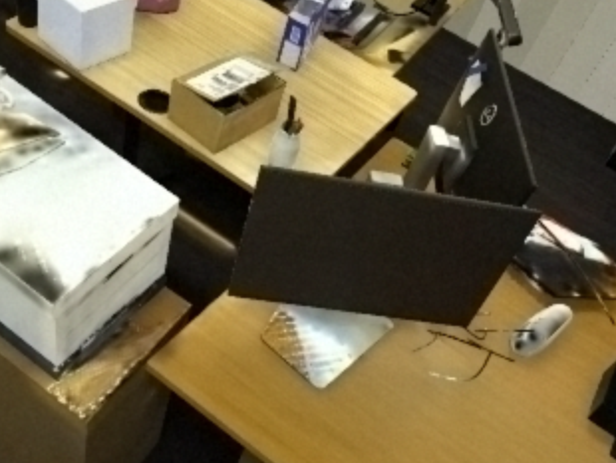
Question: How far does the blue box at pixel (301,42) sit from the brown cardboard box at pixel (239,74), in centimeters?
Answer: Approximately 30 centimetres.

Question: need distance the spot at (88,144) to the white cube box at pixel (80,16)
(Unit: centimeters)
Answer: Just about 41 centimetres.

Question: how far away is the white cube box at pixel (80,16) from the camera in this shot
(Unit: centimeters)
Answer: Estimated at 165 centimetres.

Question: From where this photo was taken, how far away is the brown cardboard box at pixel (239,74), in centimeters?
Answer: The brown cardboard box at pixel (239,74) sits about 170 centimetres away.

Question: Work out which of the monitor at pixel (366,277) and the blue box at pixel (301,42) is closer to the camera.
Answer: I'd say the monitor.

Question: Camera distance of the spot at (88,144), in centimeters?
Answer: It's roughly 141 centimetres from the lens.

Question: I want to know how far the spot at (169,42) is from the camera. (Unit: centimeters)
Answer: Roughly 193 centimetres.

